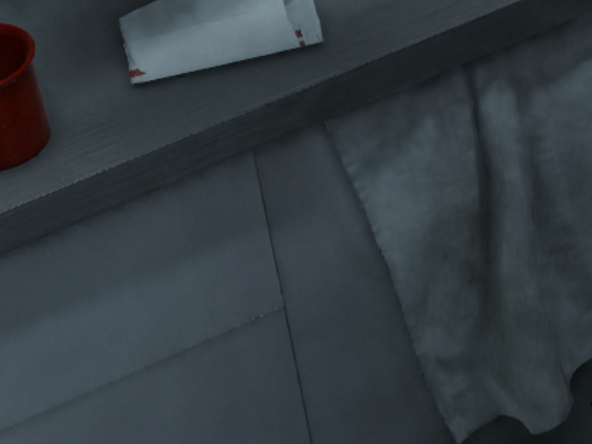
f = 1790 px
Prompt: Tell me how far into the scene the surface at <222, 390> sits, measured from the camera. Answer in m. Leave out the unit.
Response: 1.58

Prompt: How far away does the surface at <26, 102> sit from the point where this was shot, in m? Leave out the unit.
Response: 1.35

Prompt: Tell me how far it is between the surface at <584, 142> and the white towel at <214, 33>. Answer in m. Leave out the unit.
Response: 0.36

Prompt: The surface at <5, 96> — depth, in m? Leave out the unit.
Response: 1.33

Prompt: need distance the surface at <189, 166> to the surface at <5, 96>
Answer in m. Leave out the unit.
Response: 0.15

Prompt: Can you tell how far the white towel at <214, 33> is from the camera, in m? Leave out the unit.
Response: 1.45

Prompt: Camera-to-surface at <189, 166> range, in m? Leave out the unit.
Response: 1.39

Prompt: How far from the surface at <222, 390> is the surface at <119, 125>, in m? Leave out the unit.
Response: 0.30

